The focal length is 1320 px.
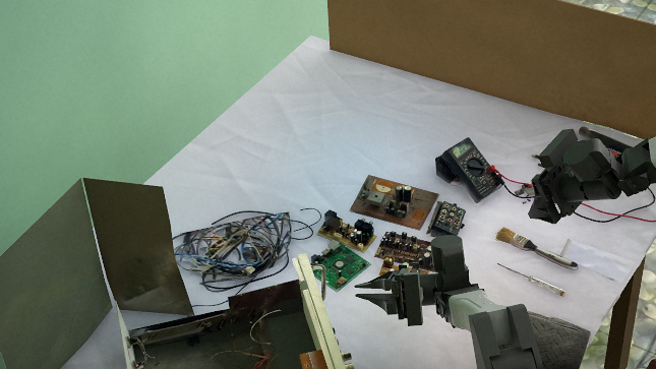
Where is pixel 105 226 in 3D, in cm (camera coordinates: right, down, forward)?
(-40.6, 7.6, 240.8)

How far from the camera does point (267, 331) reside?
97.60 inches

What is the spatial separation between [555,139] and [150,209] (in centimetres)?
75.0

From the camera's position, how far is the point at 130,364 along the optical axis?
7.654 ft

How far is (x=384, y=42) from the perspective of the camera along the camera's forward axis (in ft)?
9.970

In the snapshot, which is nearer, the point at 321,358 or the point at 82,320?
the point at 321,358

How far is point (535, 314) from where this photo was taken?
2.474 metres

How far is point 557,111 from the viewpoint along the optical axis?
114.87 inches

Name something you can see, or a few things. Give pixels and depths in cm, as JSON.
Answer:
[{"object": "brown circuit board", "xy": [393, 205], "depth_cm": 270.7}, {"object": "black multimeter", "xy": [465, 155], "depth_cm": 273.5}, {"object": "black rca jack block", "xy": [446, 219], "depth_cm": 266.1}]

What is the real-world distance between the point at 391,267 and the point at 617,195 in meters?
0.477

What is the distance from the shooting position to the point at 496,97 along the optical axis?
117.24 inches

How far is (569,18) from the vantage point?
274.5 cm

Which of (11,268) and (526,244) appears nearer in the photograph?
(11,268)

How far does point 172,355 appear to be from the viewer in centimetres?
244.6

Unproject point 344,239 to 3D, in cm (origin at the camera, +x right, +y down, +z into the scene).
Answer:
(3.3, 11.1, 265.9)

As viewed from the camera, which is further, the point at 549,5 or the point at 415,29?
the point at 415,29

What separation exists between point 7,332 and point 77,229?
0.224 metres

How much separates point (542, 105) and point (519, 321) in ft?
3.171
